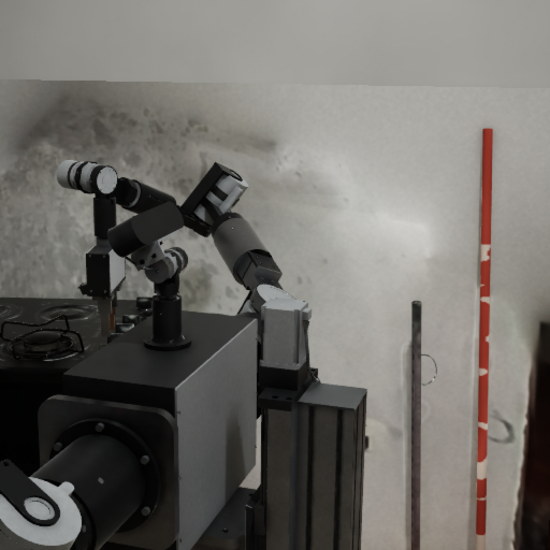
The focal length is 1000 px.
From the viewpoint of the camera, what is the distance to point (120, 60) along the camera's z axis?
95.54 inches

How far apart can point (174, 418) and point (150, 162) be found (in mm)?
1301

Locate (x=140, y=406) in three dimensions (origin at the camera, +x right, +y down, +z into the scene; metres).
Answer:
(-0.170, 0.166, 1.260)

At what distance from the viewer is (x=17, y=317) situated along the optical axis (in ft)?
7.405

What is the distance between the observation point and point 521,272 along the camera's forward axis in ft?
8.255

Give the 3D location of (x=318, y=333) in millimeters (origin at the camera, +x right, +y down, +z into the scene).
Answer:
(112, 151, 2577)

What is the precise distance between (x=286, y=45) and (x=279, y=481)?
52.40 inches

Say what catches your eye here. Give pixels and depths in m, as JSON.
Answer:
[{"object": "pan support", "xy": [80, 351], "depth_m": 2.013}]

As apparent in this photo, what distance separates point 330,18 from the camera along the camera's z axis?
2383mm

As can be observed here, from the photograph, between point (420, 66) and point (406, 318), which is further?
point (406, 318)

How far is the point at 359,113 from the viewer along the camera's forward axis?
243.5 cm

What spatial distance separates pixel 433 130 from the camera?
7.998 ft

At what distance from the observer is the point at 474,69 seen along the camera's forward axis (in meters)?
2.398

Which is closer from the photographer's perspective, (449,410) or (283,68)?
(283,68)

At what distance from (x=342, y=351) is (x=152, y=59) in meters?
0.879

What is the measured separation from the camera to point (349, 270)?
2533 millimetres

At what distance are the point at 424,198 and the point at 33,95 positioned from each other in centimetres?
99.9

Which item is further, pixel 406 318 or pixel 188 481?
pixel 406 318
